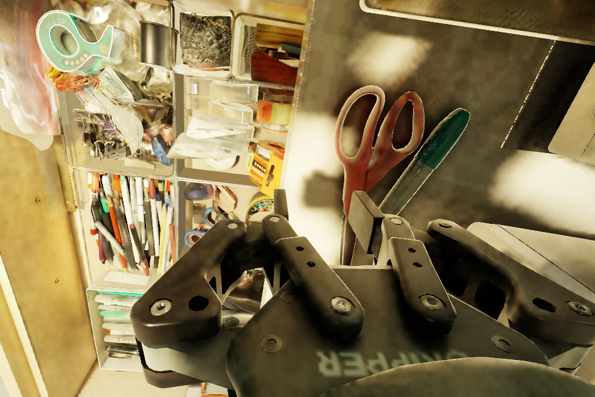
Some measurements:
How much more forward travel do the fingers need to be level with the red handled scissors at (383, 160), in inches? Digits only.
3.0
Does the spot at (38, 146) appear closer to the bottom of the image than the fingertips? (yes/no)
no
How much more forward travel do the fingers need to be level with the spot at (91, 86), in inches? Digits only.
9.5
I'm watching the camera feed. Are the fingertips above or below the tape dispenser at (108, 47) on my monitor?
below
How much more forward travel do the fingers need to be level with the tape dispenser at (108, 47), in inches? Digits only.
8.5
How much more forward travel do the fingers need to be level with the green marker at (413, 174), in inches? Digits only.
2.9
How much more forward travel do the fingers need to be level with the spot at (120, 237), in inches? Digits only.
10.2
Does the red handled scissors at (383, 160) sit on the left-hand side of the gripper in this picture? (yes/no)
no
